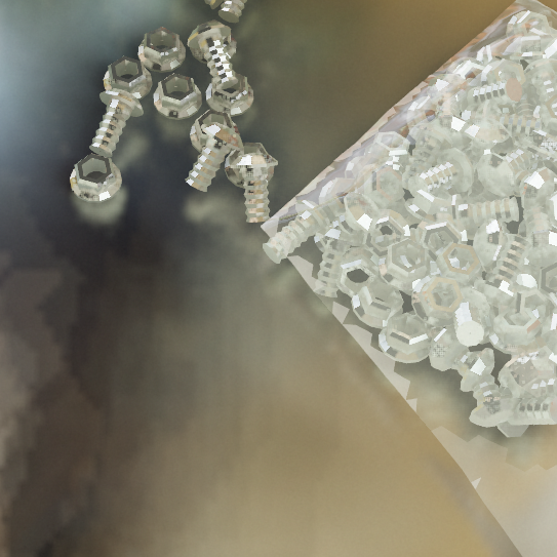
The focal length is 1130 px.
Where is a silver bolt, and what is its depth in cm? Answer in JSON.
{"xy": [249, 162], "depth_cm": 24.2}
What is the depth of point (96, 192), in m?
0.248
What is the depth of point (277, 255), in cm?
24.0
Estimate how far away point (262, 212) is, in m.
0.246
